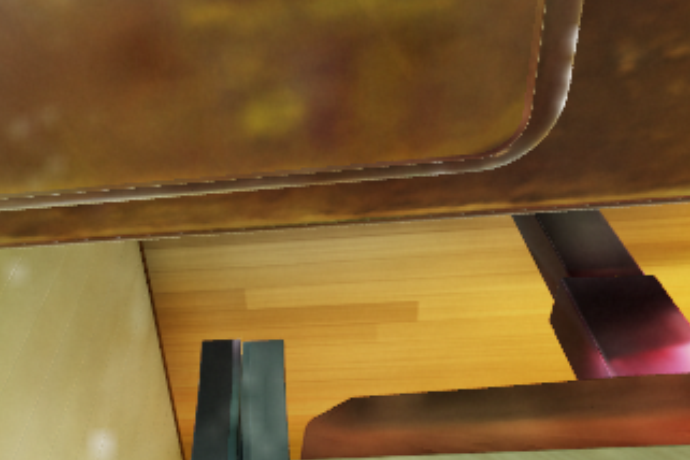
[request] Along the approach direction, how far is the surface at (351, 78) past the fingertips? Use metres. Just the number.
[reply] 0.053
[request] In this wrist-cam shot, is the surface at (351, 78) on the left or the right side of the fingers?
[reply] right
